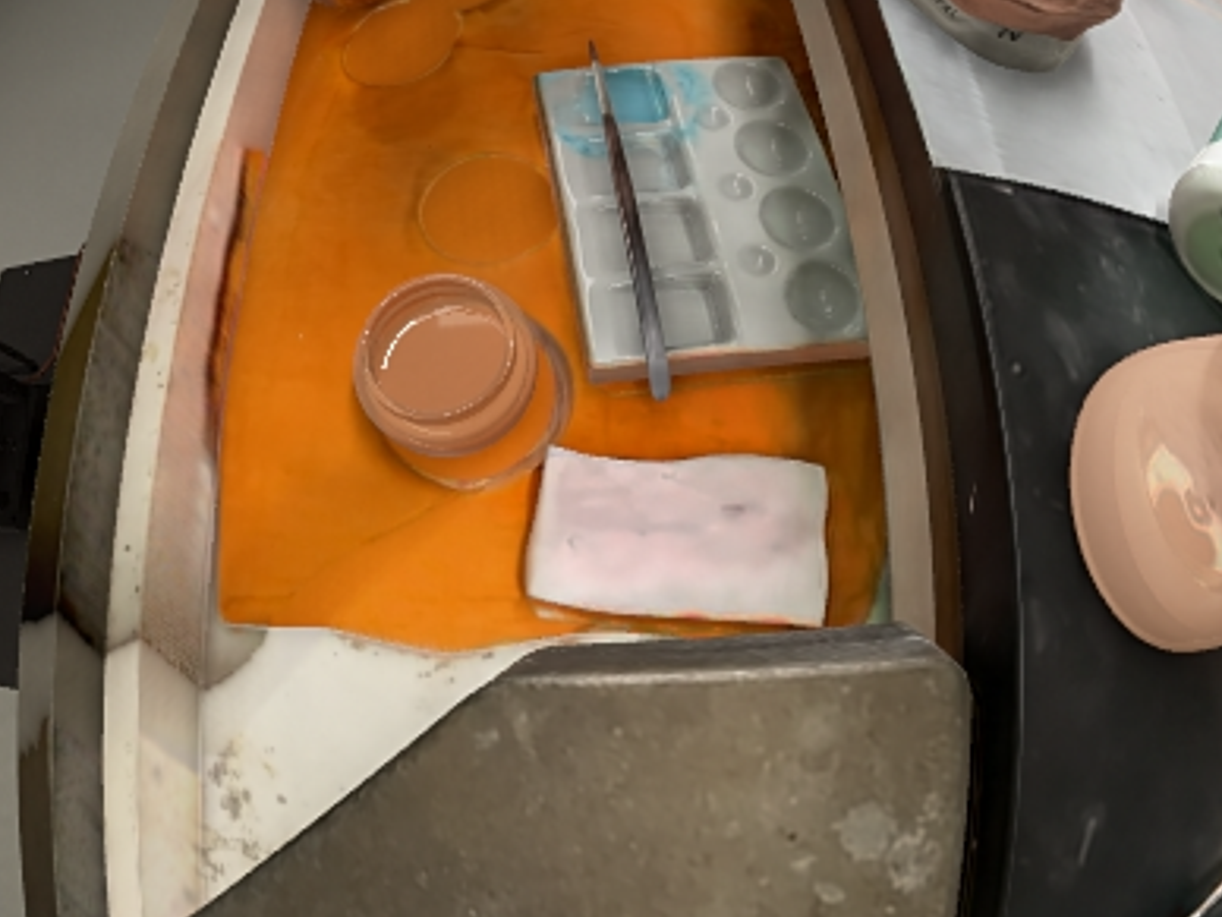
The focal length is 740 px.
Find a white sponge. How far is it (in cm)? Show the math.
Location: (628, 556)
Endpoints: (532, 525), (825, 543)
Size in the image = sqrt((825 - 532)**2 + (543 - 525)**2) = 294 px
Actual size ~ 11.8 cm
Distance = focal length * actual size / size in the image = 740 * 11.8 / 294 = 29.7 cm
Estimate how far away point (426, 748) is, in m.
0.150
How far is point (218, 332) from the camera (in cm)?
32.1
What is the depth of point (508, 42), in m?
0.357
